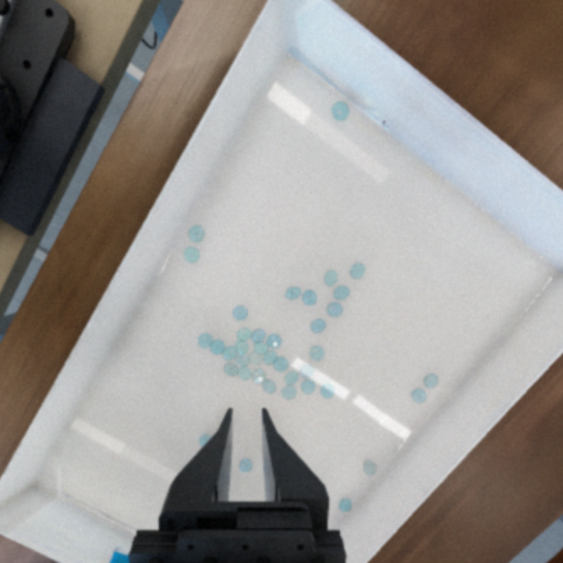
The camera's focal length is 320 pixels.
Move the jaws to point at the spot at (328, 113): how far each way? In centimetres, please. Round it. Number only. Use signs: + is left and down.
(-5, -19)
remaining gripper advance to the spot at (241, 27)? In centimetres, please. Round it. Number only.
3
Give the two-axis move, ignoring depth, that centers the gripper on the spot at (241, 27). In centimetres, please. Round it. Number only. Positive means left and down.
(0, -23)
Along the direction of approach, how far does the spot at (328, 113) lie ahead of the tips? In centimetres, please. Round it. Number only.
3
